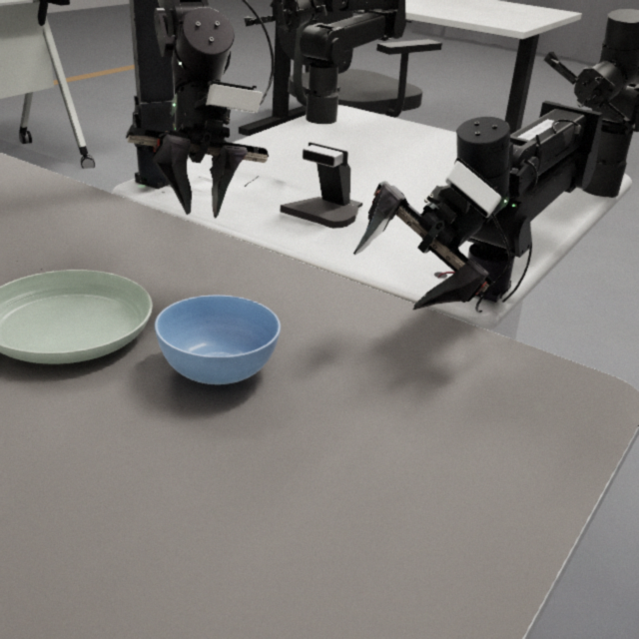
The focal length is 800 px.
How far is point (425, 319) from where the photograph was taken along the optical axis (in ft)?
3.330

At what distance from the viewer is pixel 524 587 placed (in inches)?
25.30

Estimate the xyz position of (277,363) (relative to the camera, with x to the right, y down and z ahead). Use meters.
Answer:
(-0.048, 0.050, 0.903)

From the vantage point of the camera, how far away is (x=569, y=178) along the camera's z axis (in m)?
1.159

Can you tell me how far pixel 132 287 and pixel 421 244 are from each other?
361 millimetres

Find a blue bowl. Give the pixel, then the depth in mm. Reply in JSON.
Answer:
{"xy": [229, 323], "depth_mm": 922}

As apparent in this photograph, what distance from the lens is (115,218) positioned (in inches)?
48.32

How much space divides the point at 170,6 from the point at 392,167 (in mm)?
611

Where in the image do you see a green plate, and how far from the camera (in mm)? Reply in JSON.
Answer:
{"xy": [77, 310], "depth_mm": 967}

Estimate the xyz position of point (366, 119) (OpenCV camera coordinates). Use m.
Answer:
(0.104, -0.438, 1.745)

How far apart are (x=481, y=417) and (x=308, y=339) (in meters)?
0.231

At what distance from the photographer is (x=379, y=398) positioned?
85.7cm

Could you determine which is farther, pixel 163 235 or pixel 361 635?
pixel 163 235

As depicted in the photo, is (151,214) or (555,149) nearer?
(555,149)

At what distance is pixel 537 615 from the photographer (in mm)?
620

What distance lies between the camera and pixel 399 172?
1469mm

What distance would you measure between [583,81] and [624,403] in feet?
1.943

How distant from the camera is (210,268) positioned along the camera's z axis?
3.613 ft
